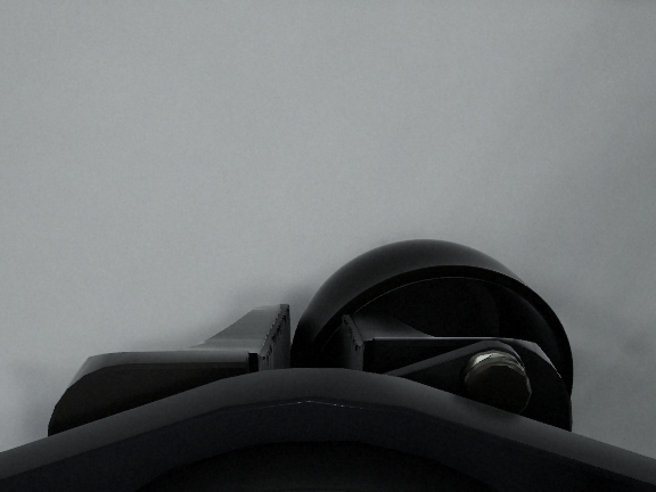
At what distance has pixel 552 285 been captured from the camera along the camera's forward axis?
23.5 centimetres

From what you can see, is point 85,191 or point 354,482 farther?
point 85,191

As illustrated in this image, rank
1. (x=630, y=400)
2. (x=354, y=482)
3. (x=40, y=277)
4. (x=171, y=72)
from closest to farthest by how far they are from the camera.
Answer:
(x=354, y=482), (x=171, y=72), (x=40, y=277), (x=630, y=400)

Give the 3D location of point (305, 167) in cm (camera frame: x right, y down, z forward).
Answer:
(-0.5, -1.9, 21.6)

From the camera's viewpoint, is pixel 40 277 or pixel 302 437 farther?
pixel 40 277

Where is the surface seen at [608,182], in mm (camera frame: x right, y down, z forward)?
(68, -15, 222)

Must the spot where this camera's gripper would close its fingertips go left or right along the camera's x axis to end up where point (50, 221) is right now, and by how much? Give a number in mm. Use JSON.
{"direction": "left", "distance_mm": 64}

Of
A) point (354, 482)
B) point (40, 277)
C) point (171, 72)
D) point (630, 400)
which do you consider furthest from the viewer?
point (630, 400)

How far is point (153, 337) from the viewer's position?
0.24 m

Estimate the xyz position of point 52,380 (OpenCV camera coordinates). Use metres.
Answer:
(-0.074, 0.036, 0.242)

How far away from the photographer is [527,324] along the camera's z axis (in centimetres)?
17.6

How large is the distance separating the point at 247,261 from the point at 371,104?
0.05 meters

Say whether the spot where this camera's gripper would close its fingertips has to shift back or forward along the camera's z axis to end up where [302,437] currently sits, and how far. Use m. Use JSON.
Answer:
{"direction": "back", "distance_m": 0.097}

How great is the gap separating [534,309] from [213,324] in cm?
10.0

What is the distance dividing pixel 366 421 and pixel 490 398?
1.8 centimetres

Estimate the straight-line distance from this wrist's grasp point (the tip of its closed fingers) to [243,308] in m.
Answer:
0.06

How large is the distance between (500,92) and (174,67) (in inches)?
2.94

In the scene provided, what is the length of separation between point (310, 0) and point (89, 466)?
0.457 ft

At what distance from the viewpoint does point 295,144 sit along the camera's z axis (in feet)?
0.70

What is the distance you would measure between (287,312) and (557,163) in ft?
0.29

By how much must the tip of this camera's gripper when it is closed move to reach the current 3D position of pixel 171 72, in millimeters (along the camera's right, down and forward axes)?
(-32, -61, 27)

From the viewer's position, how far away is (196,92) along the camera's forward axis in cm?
20.6

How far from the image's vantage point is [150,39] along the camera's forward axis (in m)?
0.20

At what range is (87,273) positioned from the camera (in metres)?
0.23

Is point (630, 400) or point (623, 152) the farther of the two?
point (630, 400)

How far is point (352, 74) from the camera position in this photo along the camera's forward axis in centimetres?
20.6

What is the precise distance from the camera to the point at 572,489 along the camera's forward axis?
0.270 feet
